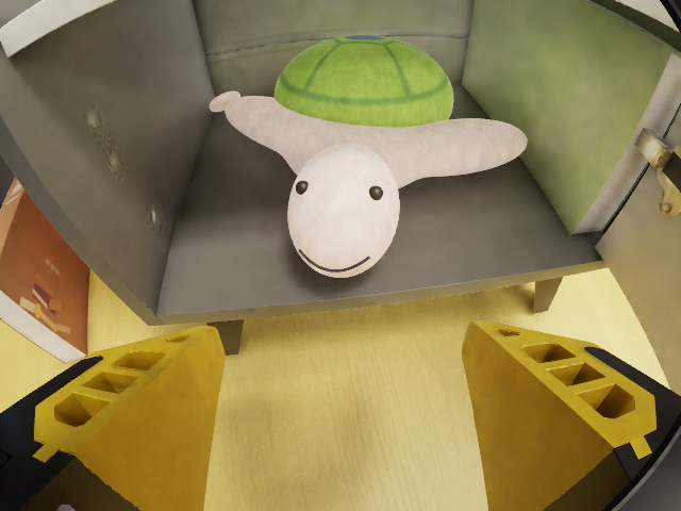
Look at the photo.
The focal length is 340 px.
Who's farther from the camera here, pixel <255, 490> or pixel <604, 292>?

Pixel <604, 292>.

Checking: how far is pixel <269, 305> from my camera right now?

Approx. 21.3 centimeters.

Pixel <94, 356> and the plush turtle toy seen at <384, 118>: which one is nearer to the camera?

Pixel <94, 356>.

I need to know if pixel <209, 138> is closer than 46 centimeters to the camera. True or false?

True.

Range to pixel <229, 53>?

Approx. 33.8 centimeters.

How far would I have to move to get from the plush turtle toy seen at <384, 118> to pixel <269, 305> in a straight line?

Approx. 15.3 centimeters.

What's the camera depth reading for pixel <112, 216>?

Approx. 16.8 centimeters.

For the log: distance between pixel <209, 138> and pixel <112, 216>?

Approx. 19.8 centimeters.

